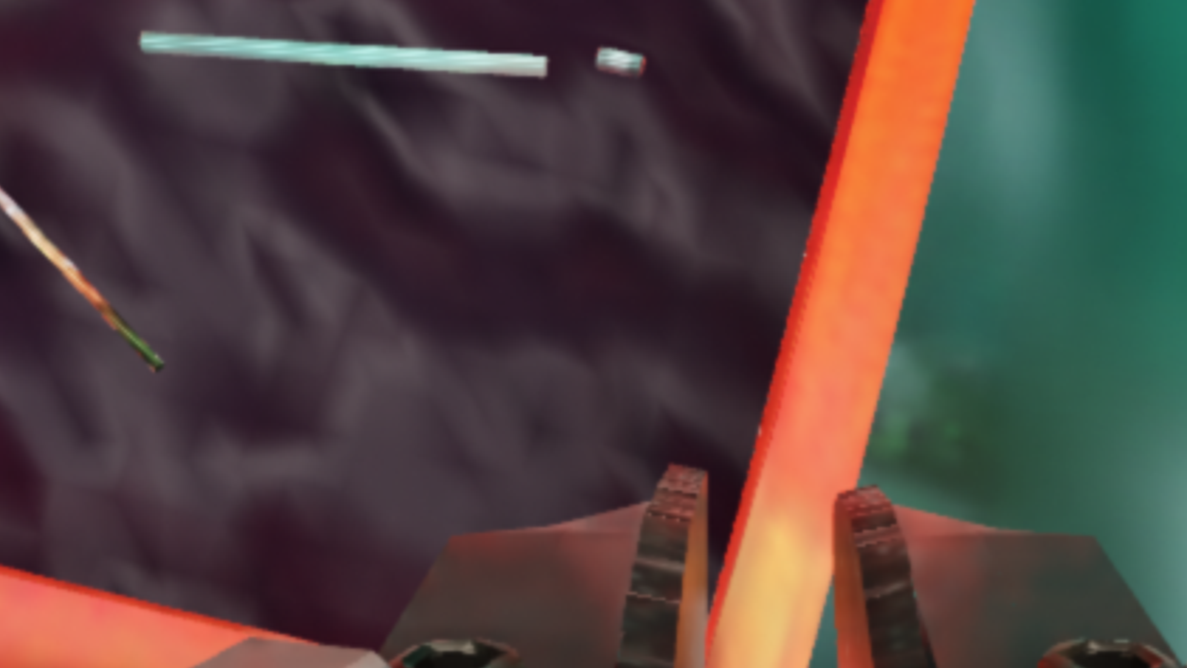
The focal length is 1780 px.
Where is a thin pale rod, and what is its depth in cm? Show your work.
Pixel: (404, 57)
Opposite edges: (141, 41), (546, 66)
Apparent span = sqrt((546 - 141)**2 + (66 - 41)**2) = 406 px
Physical span ~ 5.3 cm
Depth = focal length * physical span / apparent span = 1780 * 5.3 / 406 = 23.2 cm
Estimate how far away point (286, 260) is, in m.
0.23
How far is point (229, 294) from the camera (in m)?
0.23
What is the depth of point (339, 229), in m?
0.23
